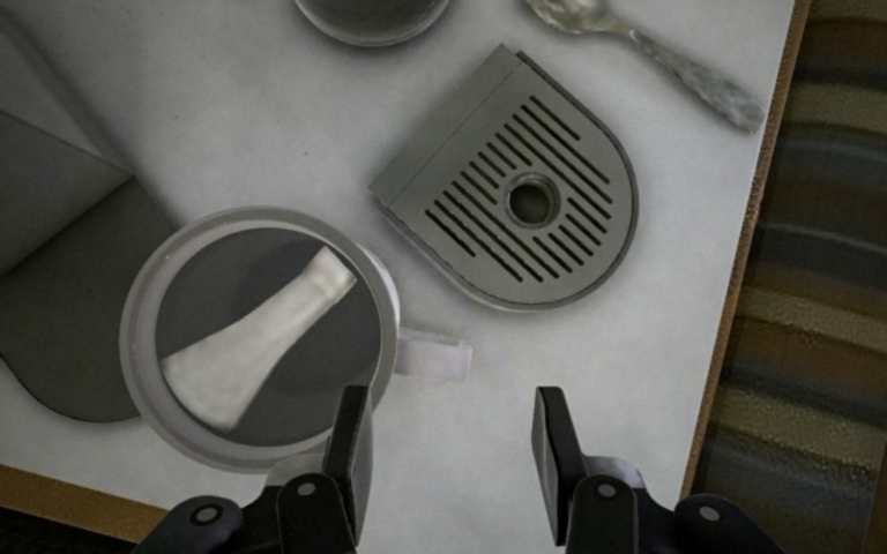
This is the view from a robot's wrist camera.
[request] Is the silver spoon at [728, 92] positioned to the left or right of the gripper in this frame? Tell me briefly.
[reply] Right, no doubt.
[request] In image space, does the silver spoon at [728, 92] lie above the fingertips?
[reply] Yes.
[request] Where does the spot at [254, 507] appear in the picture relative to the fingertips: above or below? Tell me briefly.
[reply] In the picture, the spot at [254, 507] is below the fingertips.
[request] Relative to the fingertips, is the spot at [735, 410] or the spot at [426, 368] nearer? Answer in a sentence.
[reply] The spot at [426, 368] is the closer one.
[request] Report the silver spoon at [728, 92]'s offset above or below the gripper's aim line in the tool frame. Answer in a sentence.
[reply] Move 2.9 inches up.
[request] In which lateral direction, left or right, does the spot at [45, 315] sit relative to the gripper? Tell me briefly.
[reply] Left!
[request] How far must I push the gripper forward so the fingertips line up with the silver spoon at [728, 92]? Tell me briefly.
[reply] 7.1 inches forward.
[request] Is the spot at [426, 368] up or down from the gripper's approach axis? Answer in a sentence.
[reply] It's down in the gripper's frame.
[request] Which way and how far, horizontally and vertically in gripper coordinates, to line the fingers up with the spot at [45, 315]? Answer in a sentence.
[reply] Shift 8.0 inches left and 1.2 inches down.
